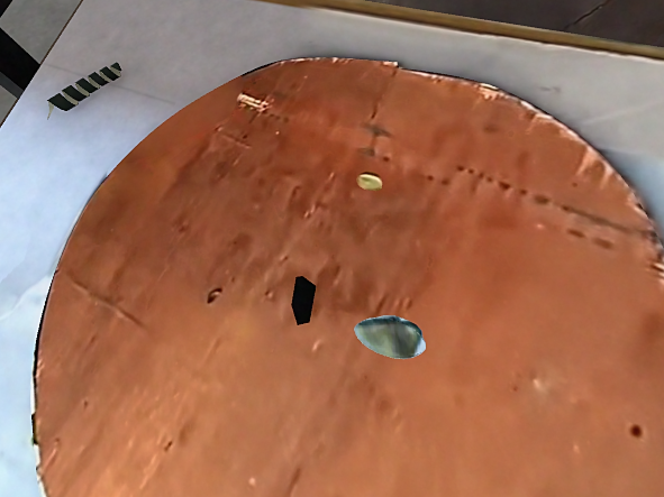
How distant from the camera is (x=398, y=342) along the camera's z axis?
288 mm

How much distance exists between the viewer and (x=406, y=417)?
0.274m

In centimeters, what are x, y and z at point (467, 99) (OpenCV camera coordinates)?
(11.5, -12.8, 34.3)

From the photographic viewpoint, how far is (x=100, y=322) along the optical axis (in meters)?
0.318

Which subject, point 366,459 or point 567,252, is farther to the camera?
point 567,252

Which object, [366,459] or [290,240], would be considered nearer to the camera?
[366,459]

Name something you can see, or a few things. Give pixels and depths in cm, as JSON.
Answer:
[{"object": "round copper-orange disk", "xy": [585, 422], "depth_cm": 26.2}, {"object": "fallen leaf", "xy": [400, 344], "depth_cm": 28.8}, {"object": "black spiral", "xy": [115, 73], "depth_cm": 40.2}]

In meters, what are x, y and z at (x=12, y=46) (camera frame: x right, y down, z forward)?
(-0.392, -0.249, 0.482)

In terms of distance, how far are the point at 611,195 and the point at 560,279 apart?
3.11 inches

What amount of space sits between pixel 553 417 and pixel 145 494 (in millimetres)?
279

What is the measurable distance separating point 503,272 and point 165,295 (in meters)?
0.260

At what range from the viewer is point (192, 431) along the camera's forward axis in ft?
0.937

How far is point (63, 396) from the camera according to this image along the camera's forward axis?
30.3 cm

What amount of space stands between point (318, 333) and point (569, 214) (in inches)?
8.15

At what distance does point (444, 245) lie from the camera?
1.007 feet

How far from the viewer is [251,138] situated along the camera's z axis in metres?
0.355

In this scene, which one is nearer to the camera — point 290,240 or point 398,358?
point 398,358

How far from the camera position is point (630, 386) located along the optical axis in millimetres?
265
